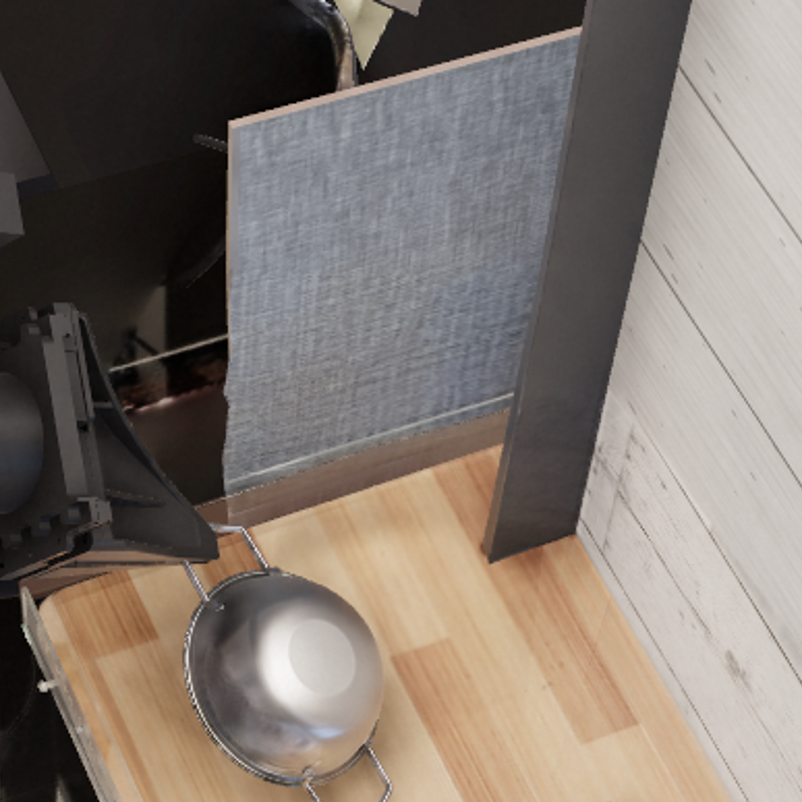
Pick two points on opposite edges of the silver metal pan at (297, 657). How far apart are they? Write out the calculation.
True size ≈ 8.8 cm
Edges: (230, 760), (345, 598)
Apparent size = √((345 − 230)² + (760 − 598)²) = 199 px
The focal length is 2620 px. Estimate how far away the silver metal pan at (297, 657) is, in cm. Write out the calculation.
Distance from the camera = focal length × true size ÷ apparent size = 2620 × 8.8 ÷ 199 = 115.9 cm
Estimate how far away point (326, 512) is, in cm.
122.3
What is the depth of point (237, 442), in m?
1.196
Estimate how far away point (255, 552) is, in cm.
113.7
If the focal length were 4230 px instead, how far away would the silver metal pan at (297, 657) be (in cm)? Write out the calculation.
Distance from the camera = focal length × true size ÷ apparent size = 4230 × 8.8 ÷ 199 = 187.1 cm
